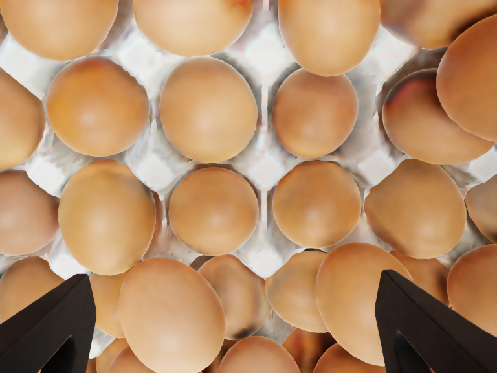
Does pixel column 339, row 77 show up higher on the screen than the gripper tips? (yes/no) Yes.
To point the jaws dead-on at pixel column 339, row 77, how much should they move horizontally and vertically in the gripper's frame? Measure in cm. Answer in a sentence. To line the gripper up with pixel column 339, row 77 in its own frame, it should move 4.4 cm to the right and 2.1 cm up.
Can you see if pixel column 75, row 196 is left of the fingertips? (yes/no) Yes
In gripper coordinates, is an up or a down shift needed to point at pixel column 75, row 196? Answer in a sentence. In the end effector's frame, pointing straight at pixel column 75, row 196 requires the gripper to move down.
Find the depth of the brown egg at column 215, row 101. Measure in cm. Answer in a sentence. The camera sees the brown egg at column 215, row 101 at a depth of 18.5 cm.
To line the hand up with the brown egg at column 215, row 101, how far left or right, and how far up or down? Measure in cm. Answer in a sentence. Getting the TCP in line with the brown egg at column 215, row 101 takes 0.8 cm to the left and 1.6 cm up.
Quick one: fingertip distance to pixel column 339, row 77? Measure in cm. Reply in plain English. Straight-line range from the fingertips to pixel column 339, row 77: 11.7 cm.
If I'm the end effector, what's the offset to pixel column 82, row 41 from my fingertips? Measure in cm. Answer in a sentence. Expressed in the hand's own frame, the displacement to pixel column 82, row 41 is 5.4 cm to the left, 4.2 cm up and 8.3 cm forward.
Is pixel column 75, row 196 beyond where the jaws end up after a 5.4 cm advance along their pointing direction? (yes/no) Yes
